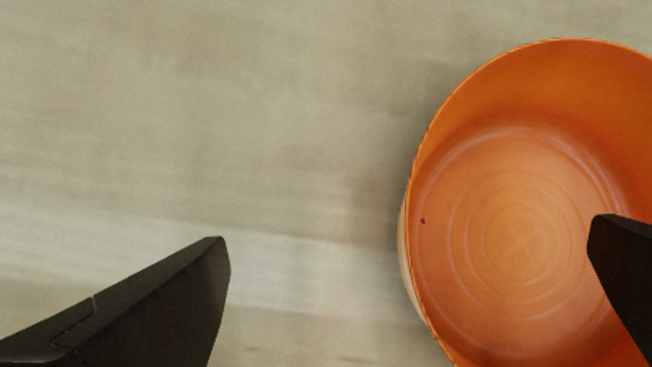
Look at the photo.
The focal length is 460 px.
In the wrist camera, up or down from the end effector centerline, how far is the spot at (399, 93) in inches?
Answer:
0.8 inches up
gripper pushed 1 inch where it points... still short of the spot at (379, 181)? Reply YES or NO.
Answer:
YES
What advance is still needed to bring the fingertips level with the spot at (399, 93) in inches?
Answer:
approx. 3.4 inches
